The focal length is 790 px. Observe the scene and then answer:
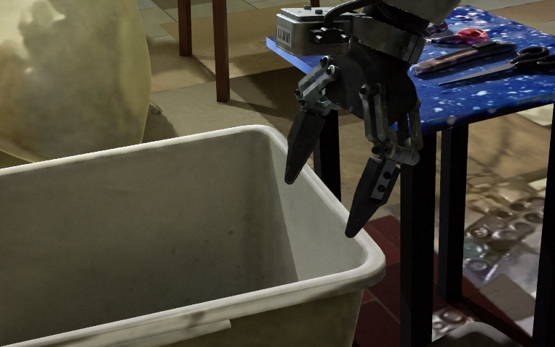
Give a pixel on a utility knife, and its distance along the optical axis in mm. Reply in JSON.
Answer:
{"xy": [482, 53], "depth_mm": 856}

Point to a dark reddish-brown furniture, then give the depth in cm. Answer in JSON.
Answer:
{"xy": [220, 56], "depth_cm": 193.6}

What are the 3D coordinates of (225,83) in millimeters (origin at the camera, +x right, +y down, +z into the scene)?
(-128, -222, 1960)

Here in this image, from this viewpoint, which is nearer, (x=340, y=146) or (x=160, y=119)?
(x=340, y=146)

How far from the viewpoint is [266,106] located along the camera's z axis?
76.28 inches

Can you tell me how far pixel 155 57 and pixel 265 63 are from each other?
35.0 cm

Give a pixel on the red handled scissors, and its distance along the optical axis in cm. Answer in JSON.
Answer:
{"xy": [469, 37], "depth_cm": 90.3}

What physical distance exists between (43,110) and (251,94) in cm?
59.4

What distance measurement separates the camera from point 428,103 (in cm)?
75.8

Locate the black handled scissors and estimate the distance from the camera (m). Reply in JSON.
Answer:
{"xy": [541, 61], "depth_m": 0.821}

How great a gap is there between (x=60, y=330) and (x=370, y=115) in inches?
25.70

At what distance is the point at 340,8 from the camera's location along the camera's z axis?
52.1cm

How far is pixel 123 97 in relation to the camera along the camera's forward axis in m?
1.676

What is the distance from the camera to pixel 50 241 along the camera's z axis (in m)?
0.992

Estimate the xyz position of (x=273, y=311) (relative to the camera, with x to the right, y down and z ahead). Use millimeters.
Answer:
(-4, 124, 709)

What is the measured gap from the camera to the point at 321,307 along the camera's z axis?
0.724m

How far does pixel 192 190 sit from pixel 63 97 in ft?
2.255

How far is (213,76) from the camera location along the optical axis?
2166 mm

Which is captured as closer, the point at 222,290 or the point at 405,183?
the point at 405,183

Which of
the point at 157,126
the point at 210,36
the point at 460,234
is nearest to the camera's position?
the point at 460,234

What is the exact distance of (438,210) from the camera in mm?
1425
